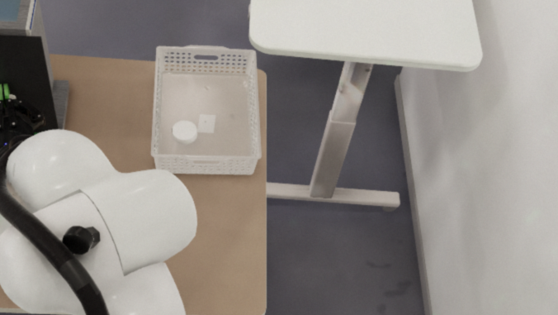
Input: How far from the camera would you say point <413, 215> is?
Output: approximately 257 cm
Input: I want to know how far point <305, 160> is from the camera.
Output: approximately 268 cm
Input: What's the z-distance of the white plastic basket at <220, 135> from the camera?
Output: approximately 157 cm
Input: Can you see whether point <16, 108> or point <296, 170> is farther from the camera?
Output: point <296, 170>
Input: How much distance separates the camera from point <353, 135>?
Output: approximately 277 cm
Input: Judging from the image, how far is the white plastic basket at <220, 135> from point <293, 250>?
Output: approximately 97 cm
